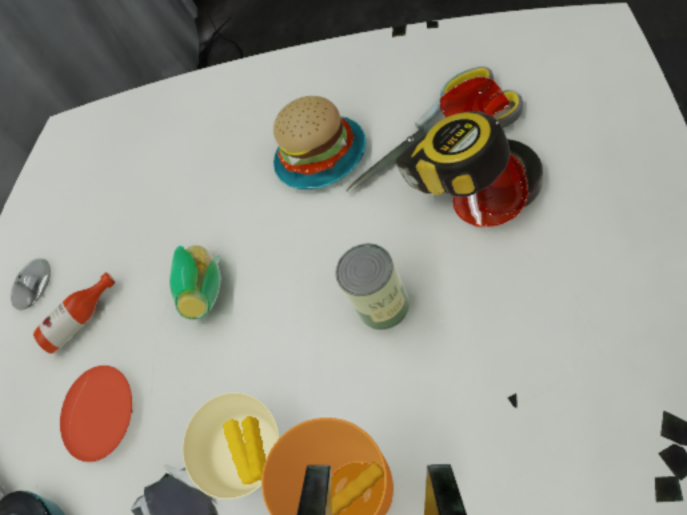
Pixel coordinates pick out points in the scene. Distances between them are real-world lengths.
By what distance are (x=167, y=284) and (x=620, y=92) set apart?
503mm

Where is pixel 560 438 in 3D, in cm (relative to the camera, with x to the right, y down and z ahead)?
(15.1, 12.7, 33.2)

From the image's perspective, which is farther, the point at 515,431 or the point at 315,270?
the point at 315,270

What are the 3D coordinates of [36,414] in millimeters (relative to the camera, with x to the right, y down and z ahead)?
(-328, 166, 480)

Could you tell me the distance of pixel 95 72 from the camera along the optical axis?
150.1 centimetres

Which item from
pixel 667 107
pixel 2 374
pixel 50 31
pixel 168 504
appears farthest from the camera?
pixel 50 31

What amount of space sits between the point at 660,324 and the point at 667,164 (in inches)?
6.33

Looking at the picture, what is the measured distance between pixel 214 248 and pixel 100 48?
1.389 m

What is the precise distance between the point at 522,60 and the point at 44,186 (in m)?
0.668

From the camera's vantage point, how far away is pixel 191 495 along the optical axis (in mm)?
385

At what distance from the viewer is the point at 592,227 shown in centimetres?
40.7

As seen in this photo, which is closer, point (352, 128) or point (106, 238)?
point (352, 128)

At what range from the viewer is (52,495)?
1.391 ft

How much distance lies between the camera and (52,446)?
0.453m

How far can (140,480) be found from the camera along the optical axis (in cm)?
40.9

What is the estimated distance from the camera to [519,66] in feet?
1.733

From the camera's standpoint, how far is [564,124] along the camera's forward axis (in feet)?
1.541
